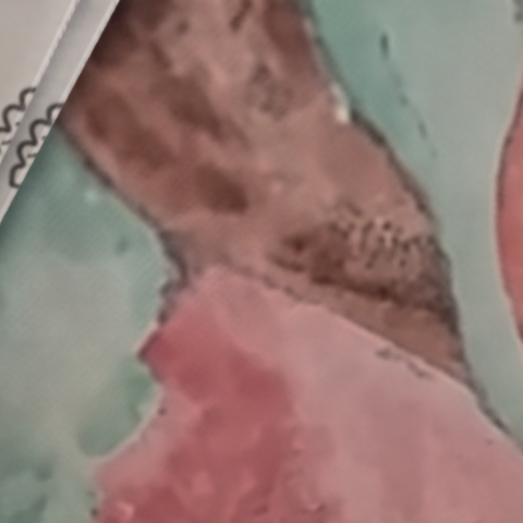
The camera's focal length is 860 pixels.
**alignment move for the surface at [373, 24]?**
right: 3.0 centimeters; up: 2.7 centimeters

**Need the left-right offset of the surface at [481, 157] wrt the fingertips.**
right: 4.9 centimeters

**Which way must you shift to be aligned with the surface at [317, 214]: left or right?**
right

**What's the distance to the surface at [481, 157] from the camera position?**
14.3 centimeters

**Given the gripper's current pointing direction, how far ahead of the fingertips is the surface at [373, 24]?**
6.1 centimeters

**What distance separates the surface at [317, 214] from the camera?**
14.2 centimeters

